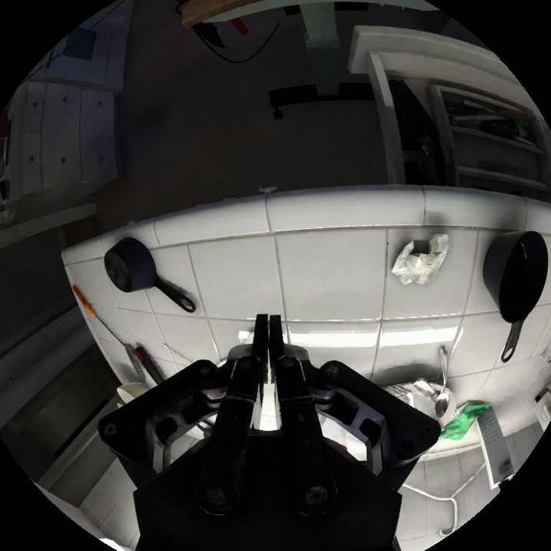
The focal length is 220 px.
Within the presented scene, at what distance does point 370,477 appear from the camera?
0.041 m

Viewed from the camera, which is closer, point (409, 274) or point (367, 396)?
point (367, 396)

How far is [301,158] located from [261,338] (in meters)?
1.089

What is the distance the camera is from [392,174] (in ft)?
0.895

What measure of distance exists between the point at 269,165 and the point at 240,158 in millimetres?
172

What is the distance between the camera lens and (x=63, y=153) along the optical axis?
2.340ft

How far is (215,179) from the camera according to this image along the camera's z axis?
1.139 meters

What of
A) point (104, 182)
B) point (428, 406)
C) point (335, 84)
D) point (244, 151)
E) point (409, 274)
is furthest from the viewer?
point (104, 182)

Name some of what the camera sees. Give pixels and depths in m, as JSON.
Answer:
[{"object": "black pan-shaped container", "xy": [511, 265], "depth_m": 0.138}, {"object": "orange-handled utensil", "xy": [132, 358], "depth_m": 0.388}]

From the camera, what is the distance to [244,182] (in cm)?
110.9

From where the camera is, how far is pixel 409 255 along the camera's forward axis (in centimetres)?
18.0

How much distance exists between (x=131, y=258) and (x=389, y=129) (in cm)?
39.9

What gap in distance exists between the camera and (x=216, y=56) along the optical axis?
2.654ft

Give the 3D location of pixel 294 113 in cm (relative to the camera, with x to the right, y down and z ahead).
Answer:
(10.1, -83.1, 89.9)

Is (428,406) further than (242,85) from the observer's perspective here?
No

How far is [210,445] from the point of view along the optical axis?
48 millimetres

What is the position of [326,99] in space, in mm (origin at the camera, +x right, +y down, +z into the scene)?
(241, -819, 758)

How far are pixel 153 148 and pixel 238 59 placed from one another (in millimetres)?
808
